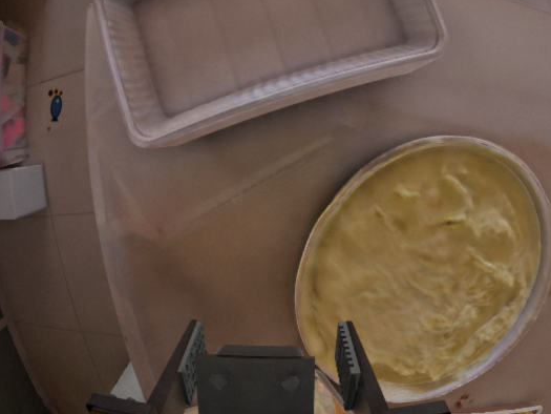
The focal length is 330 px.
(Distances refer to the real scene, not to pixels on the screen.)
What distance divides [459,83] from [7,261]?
1.945 metres

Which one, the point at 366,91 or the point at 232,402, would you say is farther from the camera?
the point at 366,91

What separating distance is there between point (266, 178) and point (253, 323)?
13.8cm

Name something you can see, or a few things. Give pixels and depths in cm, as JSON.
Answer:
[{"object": "white box", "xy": [0, 195], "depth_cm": 100.6}, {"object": "storage bin", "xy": [12, 137], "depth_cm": 107.9}]

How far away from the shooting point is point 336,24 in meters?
0.192

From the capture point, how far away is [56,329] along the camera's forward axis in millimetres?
1371

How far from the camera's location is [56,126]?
1.154 meters

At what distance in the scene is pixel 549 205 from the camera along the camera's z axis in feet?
0.780

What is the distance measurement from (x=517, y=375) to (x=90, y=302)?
1582 millimetres

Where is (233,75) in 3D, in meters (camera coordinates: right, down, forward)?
(-0.028, -0.087, 0.201)

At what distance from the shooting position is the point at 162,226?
280 millimetres

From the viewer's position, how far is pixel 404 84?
0.248m

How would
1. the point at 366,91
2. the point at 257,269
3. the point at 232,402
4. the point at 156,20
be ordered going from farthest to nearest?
the point at 257,269
the point at 366,91
the point at 156,20
the point at 232,402

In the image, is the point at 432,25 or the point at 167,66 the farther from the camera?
the point at 167,66

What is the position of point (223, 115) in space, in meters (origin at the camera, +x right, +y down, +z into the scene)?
(-0.030, -0.052, 0.179)

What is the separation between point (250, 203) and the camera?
0.273 metres

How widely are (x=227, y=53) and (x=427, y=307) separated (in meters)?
0.274

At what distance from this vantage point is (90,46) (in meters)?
0.247
